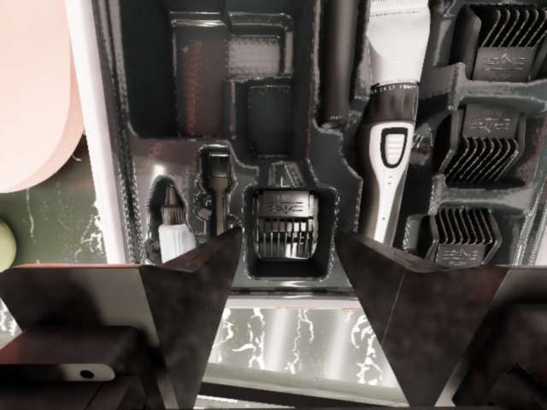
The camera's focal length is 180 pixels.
- distance from camera to the black guide comb @ 504,128?
A) 10.8 cm B) 5.2 cm
- A
- depth from camera for the small black cleaning brush @ 220,182
A) 11.3 cm B) 20.7 cm
- A
- Which one is farther, camera-wise: the point at 441,248 or the black cylinder @ 341,23?
A) the point at 441,248 B) the black cylinder @ 341,23
- A
- Not the pixel distance, the real one: how far is the point at 37,236 from the small black cleaning brush @ 220,182?
A) 7.0 cm B) 11.9 cm C) 20.3 cm
- C
- Estimate the distance from the camera to the point at 144,188.
A) 5.8 cm B) 19.5 cm C) 10.6 cm
- C
- How far is the point at 239,307 from where the picture was taken?
A) 11.3 cm B) 18.2 cm
- A
